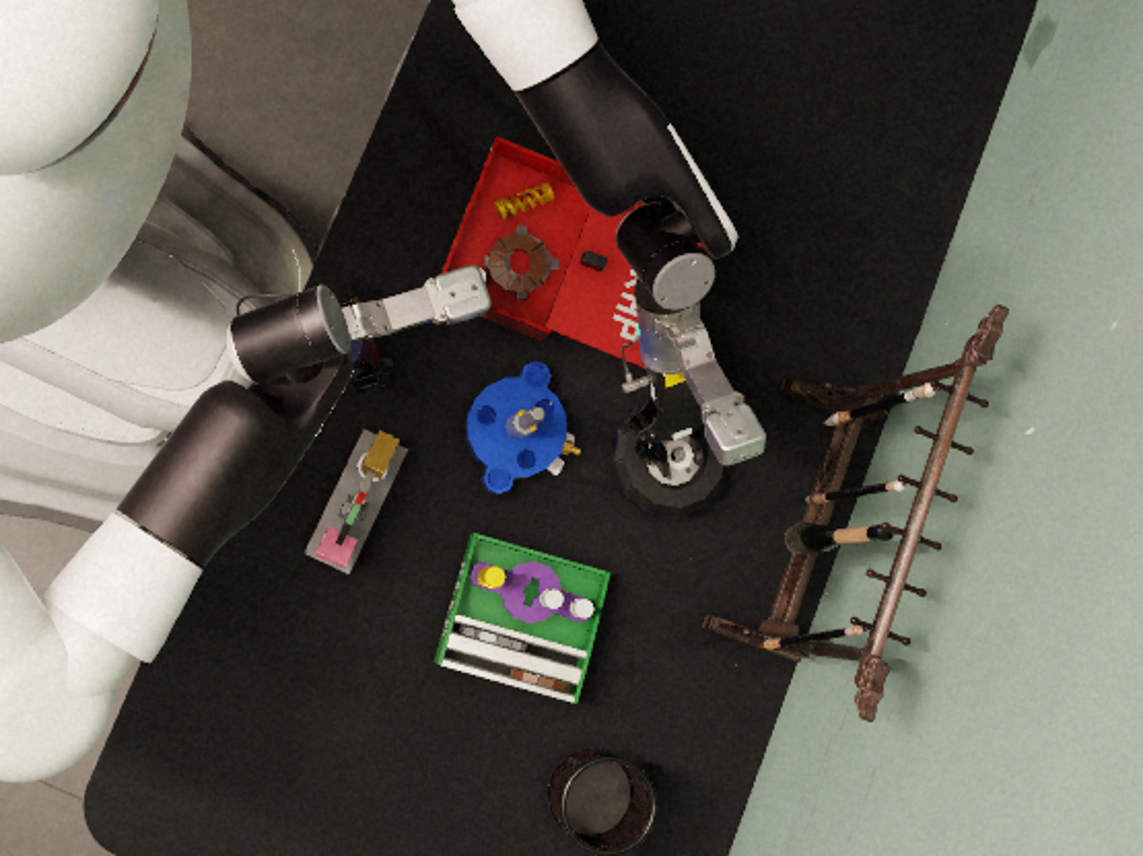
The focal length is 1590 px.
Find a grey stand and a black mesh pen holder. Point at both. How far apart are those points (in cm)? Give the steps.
Grey stand: pixel (332, 550), depth ≈ 143.8 cm
Black mesh pen holder: pixel (610, 785), depth ≈ 154.9 cm
Gap across the image ≈ 35.3 cm
Depth gap = 154.9 - 143.8 = 11.1 cm
Straight-line distance = sqrt(gap across the image^2 + depth gap^2) = sqrt(35.3^2 + 11.1^2) = 37.0 cm
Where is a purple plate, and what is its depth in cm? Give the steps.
Position in the image: (511, 587)
Edges: (529, 561), (529, 622)
Span in pixels = 622 - 561 = 61 px
True span ≈ 5.9 cm
Depth = focal length * true span / span in pixels = 1590 * 5.9 / 61 = 153.8 cm
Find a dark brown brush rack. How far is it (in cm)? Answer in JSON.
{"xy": [870, 391], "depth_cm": 149.4}
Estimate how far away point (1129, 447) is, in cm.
110.5
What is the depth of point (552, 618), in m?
1.550
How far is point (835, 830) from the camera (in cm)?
133.6
